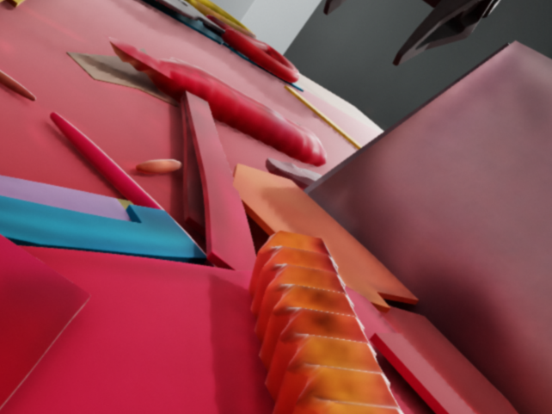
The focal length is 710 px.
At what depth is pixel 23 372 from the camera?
2.75 inches

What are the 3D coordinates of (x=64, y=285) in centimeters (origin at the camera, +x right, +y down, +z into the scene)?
(-2.6, 1.0, 8.7)

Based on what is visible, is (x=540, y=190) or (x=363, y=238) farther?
(x=363, y=238)

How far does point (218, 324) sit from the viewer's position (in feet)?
0.366

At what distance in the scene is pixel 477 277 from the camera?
0.201m

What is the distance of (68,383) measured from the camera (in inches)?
3.05

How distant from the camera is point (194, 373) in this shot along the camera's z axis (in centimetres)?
9.6

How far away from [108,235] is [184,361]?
3.5 centimetres

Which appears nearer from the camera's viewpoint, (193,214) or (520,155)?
(193,214)

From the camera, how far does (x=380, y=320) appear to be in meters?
0.165

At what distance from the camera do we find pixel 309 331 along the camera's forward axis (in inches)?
3.94

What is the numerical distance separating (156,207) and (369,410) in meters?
0.082

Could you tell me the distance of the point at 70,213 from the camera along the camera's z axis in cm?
12.0

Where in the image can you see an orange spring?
[340,396]

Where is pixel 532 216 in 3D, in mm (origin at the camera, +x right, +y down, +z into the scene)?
(70, 3, 196)

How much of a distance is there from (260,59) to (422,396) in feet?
1.294

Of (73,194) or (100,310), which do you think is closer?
(100,310)

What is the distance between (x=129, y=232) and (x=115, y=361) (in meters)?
0.045
